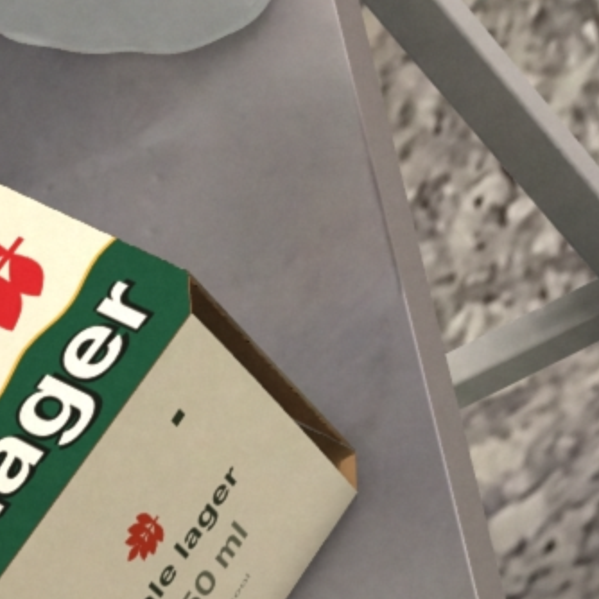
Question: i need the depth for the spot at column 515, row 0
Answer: about 3.53 meters

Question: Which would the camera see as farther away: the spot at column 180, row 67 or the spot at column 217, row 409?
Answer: the spot at column 180, row 67

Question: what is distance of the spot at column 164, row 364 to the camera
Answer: about 2.06 meters

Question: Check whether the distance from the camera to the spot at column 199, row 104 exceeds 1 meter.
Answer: yes

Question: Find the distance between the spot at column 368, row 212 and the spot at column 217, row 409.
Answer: about 0.23 meters

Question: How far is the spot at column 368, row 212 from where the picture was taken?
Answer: about 2.29 meters

